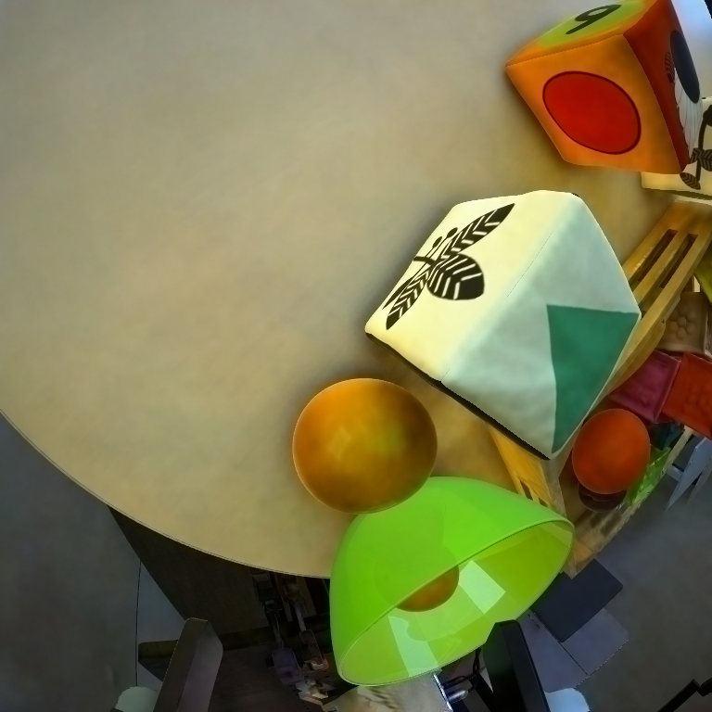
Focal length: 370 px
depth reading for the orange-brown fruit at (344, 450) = 13 cm
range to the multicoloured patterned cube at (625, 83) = 10 cm
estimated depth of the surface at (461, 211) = 14 cm
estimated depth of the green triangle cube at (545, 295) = 10 cm
